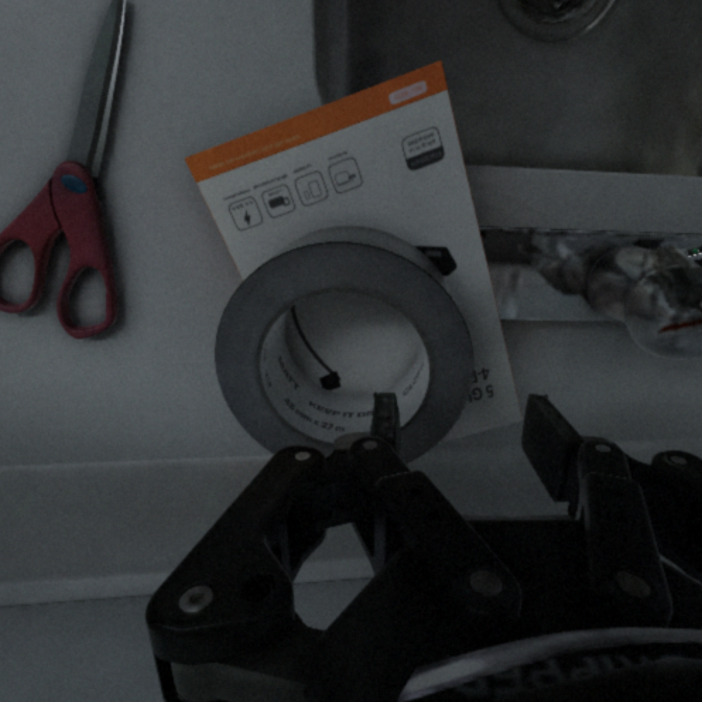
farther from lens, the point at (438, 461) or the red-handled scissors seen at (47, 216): point at (438, 461)
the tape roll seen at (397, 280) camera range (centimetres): 18
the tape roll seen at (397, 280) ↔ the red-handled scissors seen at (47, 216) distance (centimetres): 20
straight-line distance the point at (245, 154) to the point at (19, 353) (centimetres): 20
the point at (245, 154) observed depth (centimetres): 22
